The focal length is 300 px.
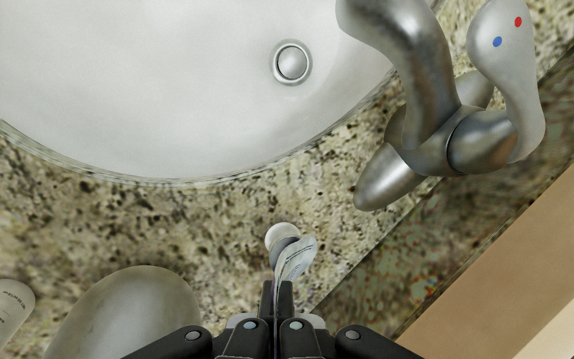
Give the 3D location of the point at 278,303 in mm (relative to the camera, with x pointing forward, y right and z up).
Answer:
(122, -3, -51)

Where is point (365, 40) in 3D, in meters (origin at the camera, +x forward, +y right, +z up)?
(0.169, 0.045, 0.079)

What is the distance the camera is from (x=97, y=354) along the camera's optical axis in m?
0.141

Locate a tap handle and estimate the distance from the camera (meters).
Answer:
(493, 36), 0.115 meters

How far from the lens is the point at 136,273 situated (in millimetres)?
201

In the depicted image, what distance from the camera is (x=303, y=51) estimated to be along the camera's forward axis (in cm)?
37.1

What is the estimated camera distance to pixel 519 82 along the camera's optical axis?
0.126m

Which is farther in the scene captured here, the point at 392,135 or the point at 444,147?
the point at 392,135

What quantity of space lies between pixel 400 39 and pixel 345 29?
0.110 feet

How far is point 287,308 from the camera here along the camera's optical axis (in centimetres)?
11.9

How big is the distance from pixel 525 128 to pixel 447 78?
5.0 centimetres

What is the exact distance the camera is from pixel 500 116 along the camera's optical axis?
0.156 m

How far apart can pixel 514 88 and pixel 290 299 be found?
13.2 centimetres

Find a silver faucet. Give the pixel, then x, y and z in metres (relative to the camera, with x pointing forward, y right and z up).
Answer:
(422, 123), at (0.200, 0.091, 0.037)

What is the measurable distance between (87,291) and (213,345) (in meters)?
0.141

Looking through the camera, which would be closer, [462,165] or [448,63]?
[448,63]

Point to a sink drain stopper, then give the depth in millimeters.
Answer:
[288, 60], 361 millimeters

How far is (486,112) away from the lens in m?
0.178

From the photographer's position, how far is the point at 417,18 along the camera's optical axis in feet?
0.496

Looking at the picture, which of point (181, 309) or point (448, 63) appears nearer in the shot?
point (448, 63)
